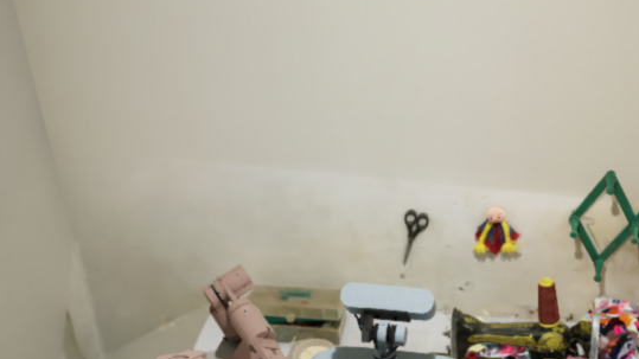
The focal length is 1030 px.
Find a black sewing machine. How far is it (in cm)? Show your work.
Pixel: (556, 345)
Edges: (447, 326), (600, 347)
Size in pixels = √((600 − 447)² + (347 − 326)²) = 154 px
True size ≈ 37.1 cm
Depth = focal length × true size ÷ size in pixels = 1030 × 37.1 ÷ 154 = 248.1 cm
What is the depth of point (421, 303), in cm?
167.5
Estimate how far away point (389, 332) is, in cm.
167.4
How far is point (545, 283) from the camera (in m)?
2.46
